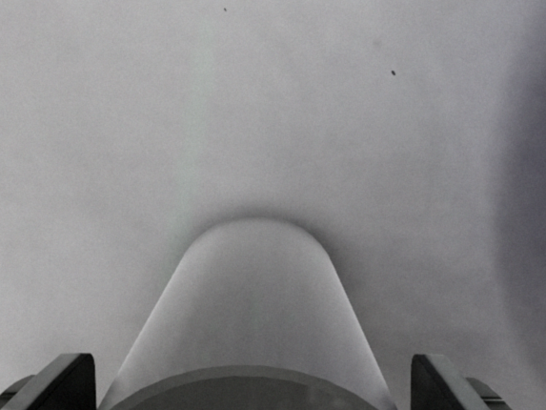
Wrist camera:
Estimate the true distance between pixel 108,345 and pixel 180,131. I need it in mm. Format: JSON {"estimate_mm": 76}
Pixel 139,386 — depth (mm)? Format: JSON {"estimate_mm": 105}
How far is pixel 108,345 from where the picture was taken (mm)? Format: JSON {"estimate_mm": 214}
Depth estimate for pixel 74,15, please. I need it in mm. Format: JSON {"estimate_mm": 185}
